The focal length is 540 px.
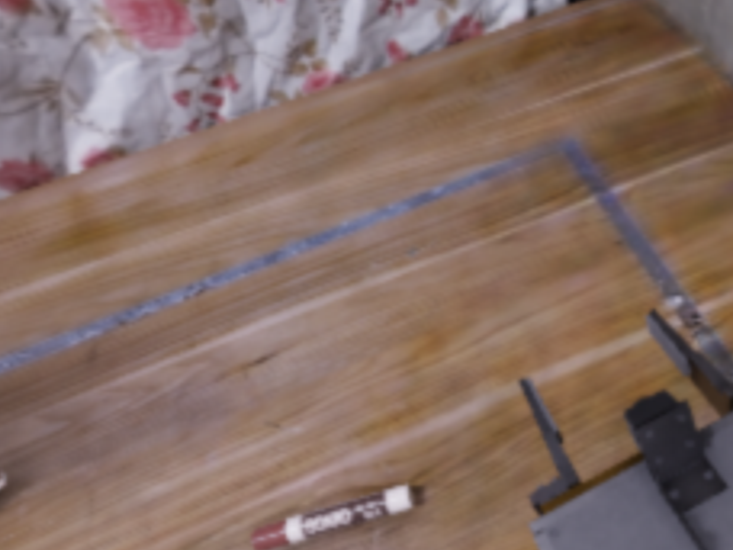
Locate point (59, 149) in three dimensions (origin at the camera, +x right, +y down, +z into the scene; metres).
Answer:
(-0.337, -0.142, 0.838)

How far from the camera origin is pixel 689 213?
48.3cm

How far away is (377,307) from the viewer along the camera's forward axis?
553 millimetres

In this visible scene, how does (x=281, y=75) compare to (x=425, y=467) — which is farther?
(x=281, y=75)

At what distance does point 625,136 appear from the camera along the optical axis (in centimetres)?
57.6

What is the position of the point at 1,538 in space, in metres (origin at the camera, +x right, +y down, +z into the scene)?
(-0.280, 0.227, 0.545)

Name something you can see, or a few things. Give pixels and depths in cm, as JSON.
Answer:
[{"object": "marker", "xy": [358, 509], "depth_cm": 41.6}]

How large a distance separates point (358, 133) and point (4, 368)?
44.0cm

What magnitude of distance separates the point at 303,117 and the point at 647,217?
46.7 centimetres

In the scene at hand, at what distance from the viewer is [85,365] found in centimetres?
63.7

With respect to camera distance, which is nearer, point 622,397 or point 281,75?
point 622,397

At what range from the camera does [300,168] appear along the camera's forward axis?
721mm

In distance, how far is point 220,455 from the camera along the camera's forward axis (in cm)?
51.5

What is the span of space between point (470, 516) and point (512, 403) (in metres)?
0.099

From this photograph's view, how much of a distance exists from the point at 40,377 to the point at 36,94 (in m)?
0.332

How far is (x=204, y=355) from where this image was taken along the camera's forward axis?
0.592m

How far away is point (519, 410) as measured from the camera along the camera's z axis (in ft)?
1.415
